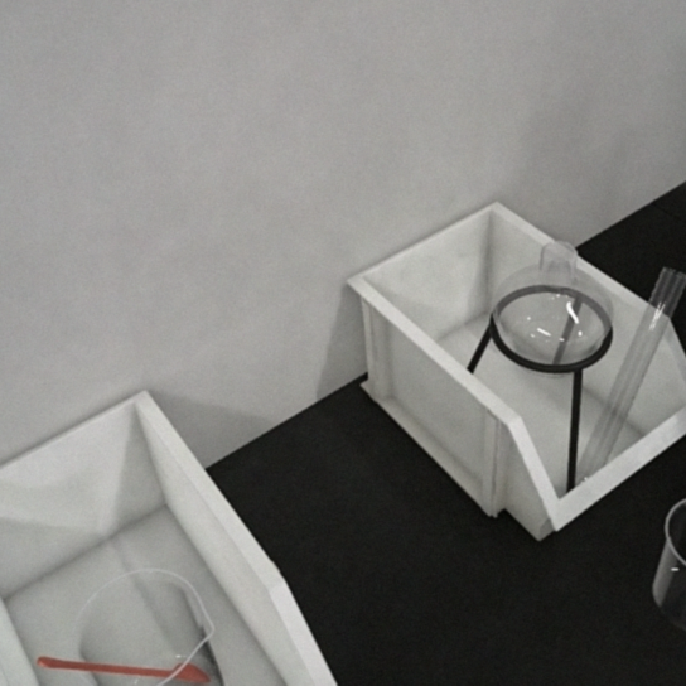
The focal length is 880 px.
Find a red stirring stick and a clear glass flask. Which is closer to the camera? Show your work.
Red stirring stick: at (100, 667), depth ≈ 46.2 cm
Clear glass flask: at (560, 324), depth ≈ 54.1 cm
Comparison: 46.2 < 54.1
Closer: red stirring stick
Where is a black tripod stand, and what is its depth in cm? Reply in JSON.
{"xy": [581, 363], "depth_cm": 55.4}
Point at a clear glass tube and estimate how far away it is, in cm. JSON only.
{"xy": [648, 342], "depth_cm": 58.8}
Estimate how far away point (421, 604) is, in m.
0.575
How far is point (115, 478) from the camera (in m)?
0.597
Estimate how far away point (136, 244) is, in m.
0.518
